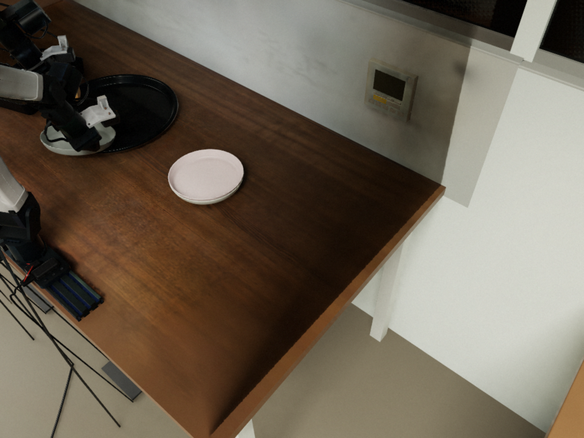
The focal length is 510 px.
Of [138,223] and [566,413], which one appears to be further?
[138,223]

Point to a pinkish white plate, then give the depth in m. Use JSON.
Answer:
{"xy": [210, 172], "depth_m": 1.288}

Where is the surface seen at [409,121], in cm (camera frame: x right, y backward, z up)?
(27.7, -121.4, 23.0)

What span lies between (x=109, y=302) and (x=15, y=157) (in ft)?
1.87

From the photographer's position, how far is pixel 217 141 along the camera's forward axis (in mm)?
1384

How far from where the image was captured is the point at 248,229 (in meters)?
1.17

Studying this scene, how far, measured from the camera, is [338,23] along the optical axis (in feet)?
3.88

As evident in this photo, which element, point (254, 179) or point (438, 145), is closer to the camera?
point (438, 145)

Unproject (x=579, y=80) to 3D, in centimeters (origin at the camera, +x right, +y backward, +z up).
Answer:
(51.9, -92.6, 25.1)

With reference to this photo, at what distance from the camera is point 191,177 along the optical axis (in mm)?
1276

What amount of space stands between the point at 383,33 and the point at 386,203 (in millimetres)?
384

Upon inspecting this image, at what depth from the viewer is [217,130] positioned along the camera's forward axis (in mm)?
1416

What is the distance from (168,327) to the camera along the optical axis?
100.7 cm

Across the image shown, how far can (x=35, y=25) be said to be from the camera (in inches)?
48.29

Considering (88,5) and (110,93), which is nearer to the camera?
(110,93)

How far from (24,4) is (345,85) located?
780mm

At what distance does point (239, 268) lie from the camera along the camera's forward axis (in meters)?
1.10

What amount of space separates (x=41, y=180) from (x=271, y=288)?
2.206ft
